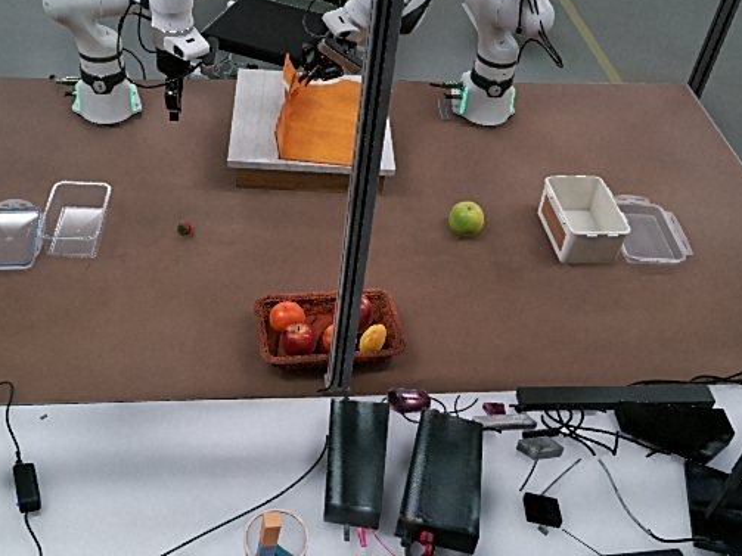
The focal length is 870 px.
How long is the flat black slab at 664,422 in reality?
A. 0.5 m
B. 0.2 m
B. 0.2 m
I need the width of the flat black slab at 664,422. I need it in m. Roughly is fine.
0.1 m
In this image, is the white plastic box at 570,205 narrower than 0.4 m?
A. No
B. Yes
B. Yes
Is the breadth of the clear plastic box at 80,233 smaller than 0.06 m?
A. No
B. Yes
A. No
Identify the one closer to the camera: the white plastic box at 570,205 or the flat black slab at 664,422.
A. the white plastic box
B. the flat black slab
B. the flat black slab
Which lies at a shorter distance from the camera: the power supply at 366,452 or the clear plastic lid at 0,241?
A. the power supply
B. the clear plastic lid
A. the power supply
